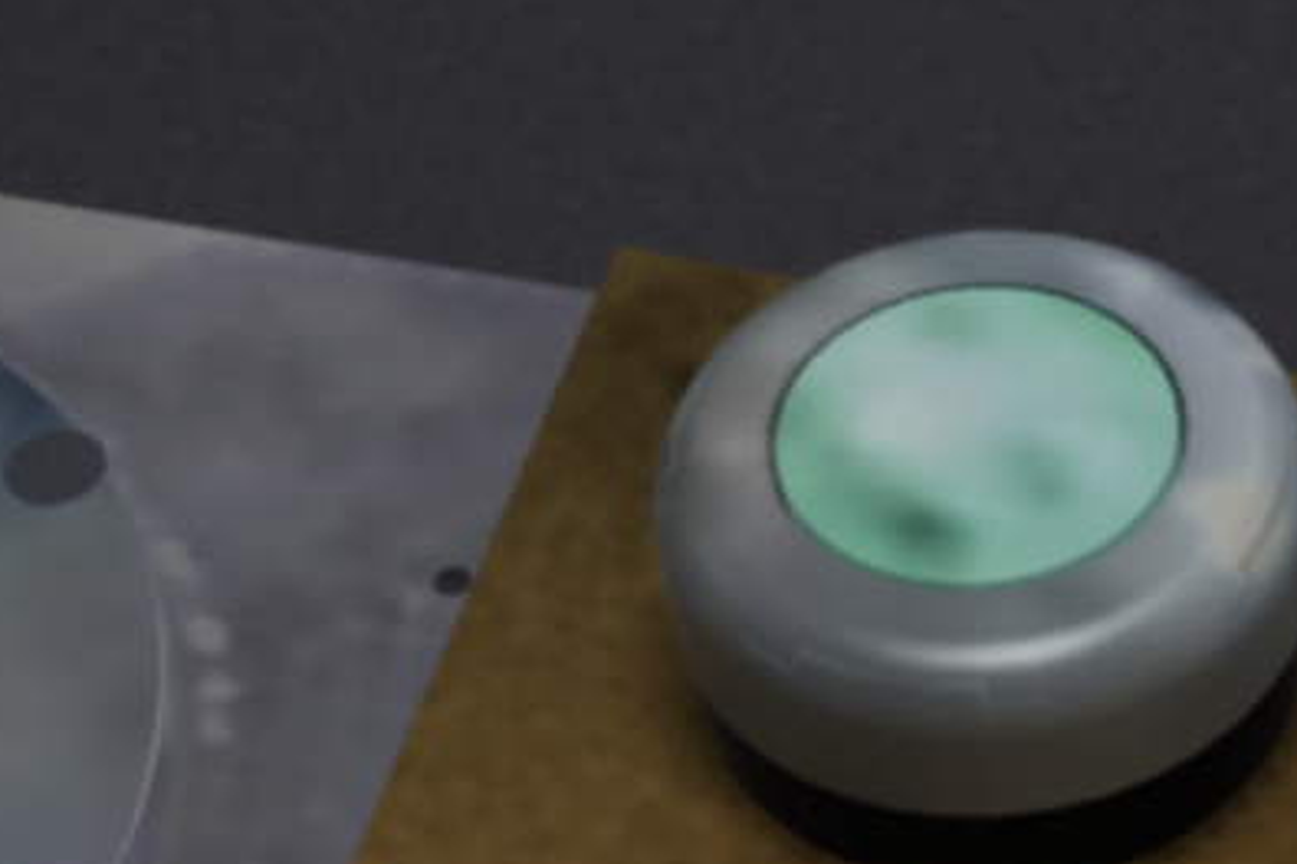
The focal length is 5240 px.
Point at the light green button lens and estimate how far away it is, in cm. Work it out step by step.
Position in the image: (1012, 389)
Edges: (775, 440), (1177, 440)
Apparent span = 1177 - 775 = 402 px
True span ≈ 4.4 cm
Depth = focal length × true span / apparent span = 5240 × 4.4 / 402 = 57.4 cm
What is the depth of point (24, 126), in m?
2.520
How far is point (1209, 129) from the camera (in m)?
2.417
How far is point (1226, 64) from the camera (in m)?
2.446
